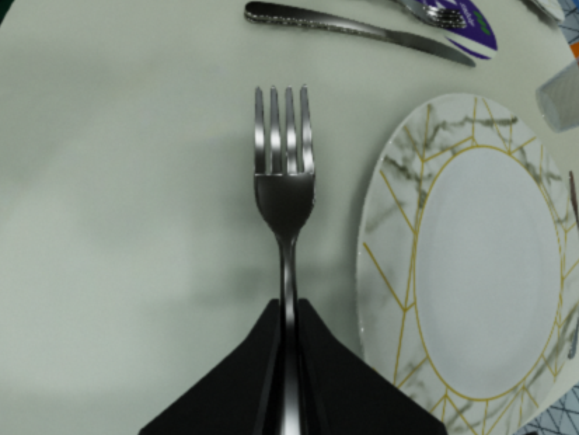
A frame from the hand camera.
Let me know the depth of the silver knife at (286,13). Answer in a sentence.
The silver knife at (286,13) sits about 17.3cm away.
In this picture, how far from the camera is the metal fork at (425,16)? Answer in a sentence.
Its depth is about 21.6cm.
Of the surface at (96,376) and the surface at (80,75), which sits deeper in the scene? Answer in a sentence.
The surface at (80,75) is more distant.
depth from camera for the surface at (27,387)
Tell me briefly.
Somewhere near 10.4cm.
What's the camera depth reading for the surface at (522,340)? Tell me briefly.
18.1cm from the camera.
Can you estimate how far the metal fork at (425,16) is from the silver knife at (286,13)? Tell me briefly.
Best guess: 13.6cm.
